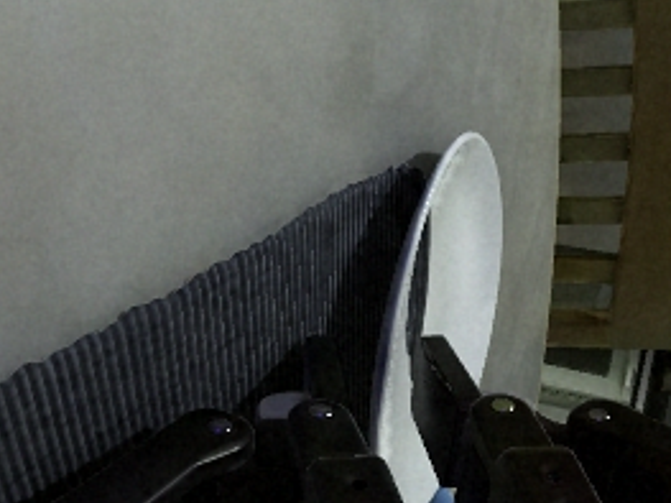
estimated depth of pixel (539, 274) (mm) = 471
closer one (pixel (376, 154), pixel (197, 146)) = pixel (197, 146)
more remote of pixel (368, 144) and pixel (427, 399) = pixel (368, 144)
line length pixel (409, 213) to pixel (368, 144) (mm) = 29
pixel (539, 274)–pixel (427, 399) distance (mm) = 340
